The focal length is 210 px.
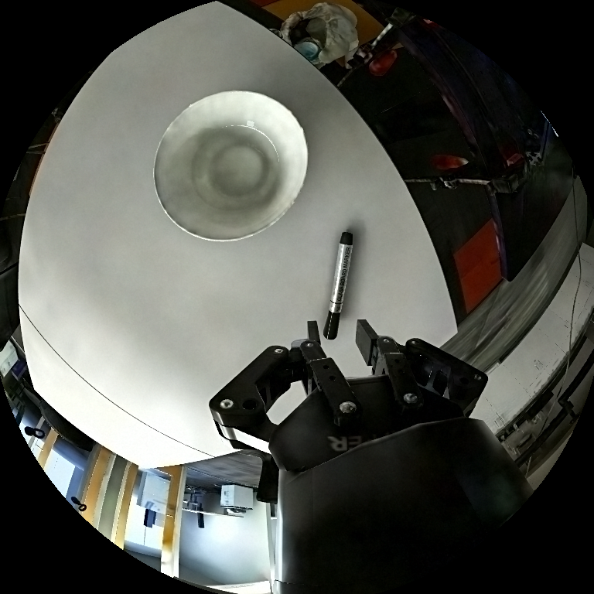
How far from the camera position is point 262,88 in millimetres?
143

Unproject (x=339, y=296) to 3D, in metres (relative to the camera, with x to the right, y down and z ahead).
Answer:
(0.050, 0.000, 0.248)

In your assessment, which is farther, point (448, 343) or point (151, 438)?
point (448, 343)

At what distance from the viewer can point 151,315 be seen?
25.5 cm

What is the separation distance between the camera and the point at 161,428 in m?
0.413

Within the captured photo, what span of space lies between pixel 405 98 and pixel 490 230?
1036 mm

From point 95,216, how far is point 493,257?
78.19 inches

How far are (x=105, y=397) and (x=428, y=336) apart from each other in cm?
77.3

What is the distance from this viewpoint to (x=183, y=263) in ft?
0.744

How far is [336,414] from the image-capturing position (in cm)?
6.5

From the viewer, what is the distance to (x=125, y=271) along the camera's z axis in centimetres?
21.9

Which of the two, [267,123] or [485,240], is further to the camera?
[485,240]

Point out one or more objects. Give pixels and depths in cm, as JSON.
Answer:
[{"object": "marker", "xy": [343, 253], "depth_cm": 22.6}, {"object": "white bowl", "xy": [250, 174], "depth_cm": 17.9}]

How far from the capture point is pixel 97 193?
0.163 metres

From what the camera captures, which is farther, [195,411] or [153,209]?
[195,411]

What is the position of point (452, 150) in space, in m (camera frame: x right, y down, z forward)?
(0.864, -0.816, 0.750)

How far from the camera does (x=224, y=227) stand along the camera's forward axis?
17.0cm

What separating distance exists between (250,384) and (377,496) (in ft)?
0.240
